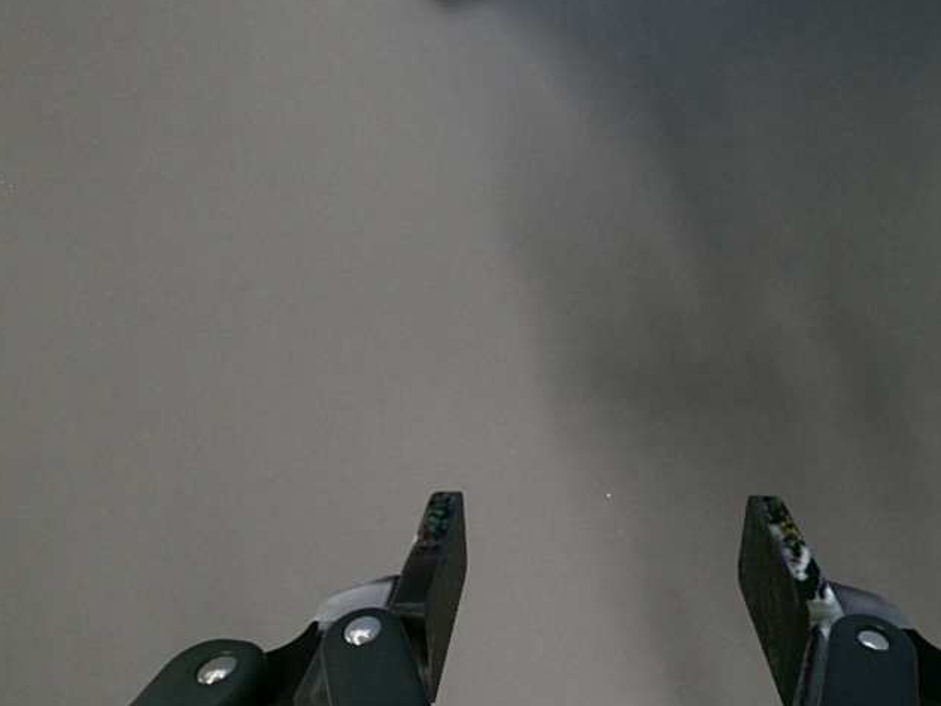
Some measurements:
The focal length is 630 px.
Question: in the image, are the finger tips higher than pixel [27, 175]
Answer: No.

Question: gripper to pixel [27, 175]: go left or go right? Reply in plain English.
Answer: Pixel [27, 175]? left.

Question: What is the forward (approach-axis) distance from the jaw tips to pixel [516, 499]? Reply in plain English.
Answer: Still 89 mm.

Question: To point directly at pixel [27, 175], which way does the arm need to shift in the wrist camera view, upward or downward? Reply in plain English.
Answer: Shift up, then it points at pixel [27, 175].

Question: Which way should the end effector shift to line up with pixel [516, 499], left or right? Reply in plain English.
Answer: Looks like left.

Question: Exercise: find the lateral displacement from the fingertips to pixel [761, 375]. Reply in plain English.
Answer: It's 66 mm to the right.

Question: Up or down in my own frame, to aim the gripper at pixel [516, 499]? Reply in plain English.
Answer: Shift down.

